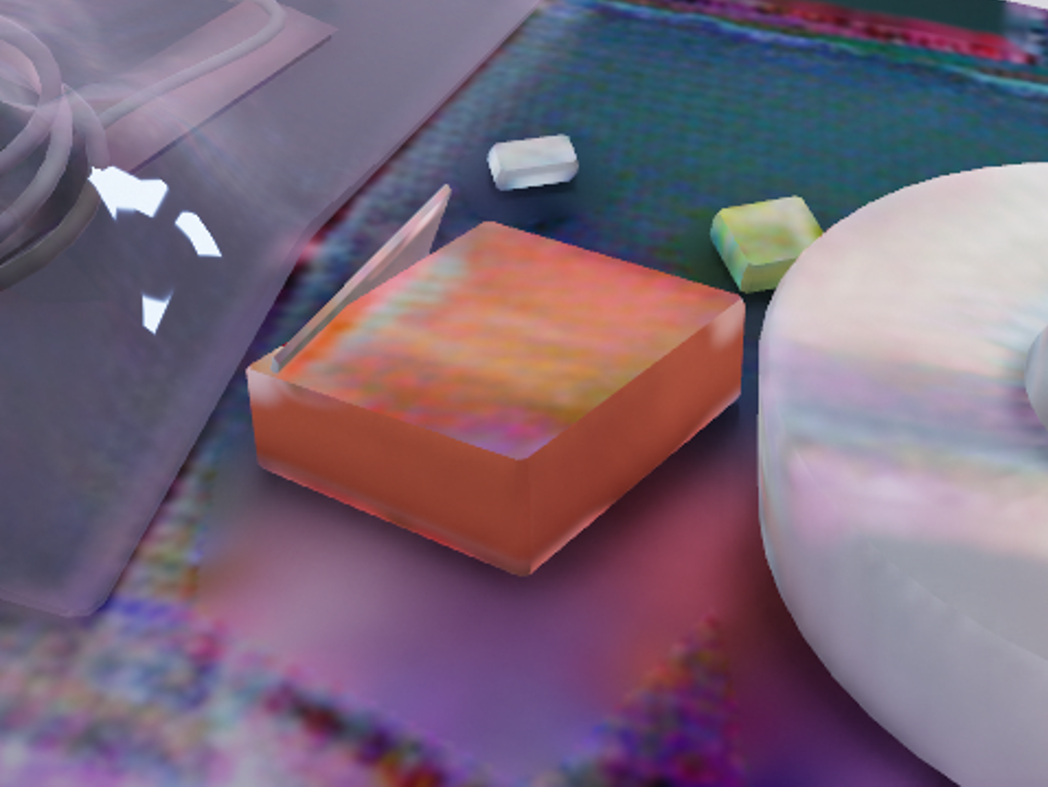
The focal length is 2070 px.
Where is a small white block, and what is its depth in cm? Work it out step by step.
Position in the image: (547, 165)
Edge pixels: (491, 168), (576, 156)
Size in pixels = sqrt((576 - 491)^2 + (168 - 156)^2) = 86 px
Actual size: about 1.2 cm
Distance from the camera = focal length * actual size / size in pixels = 2070 * 1.2 / 86 = 28.9 cm
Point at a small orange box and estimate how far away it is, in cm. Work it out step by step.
Position in the image: (555, 365)
Edge pixels: (322, 308), (672, 453)
Size in pixels = sqrt((672 - 322)^2 + (453 - 308)^2) = 379 px
Actual size: about 4.5 cm
Distance from the camera = focal length * actual size / size in pixels = 2070 * 4.5 / 379 = 24.6 cm
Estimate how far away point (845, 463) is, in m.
0.216
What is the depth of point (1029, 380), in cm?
24.0
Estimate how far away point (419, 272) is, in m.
0.254
